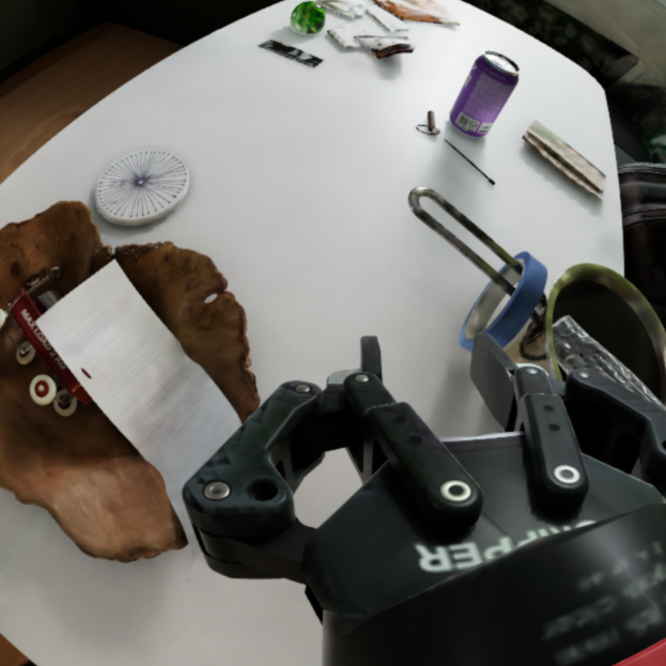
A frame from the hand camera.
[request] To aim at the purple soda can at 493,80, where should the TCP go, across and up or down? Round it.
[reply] 15cm right, 21cm up
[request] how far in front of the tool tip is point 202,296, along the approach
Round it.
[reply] 11cm
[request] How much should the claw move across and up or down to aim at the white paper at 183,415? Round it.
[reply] 15cm left, 7cm down
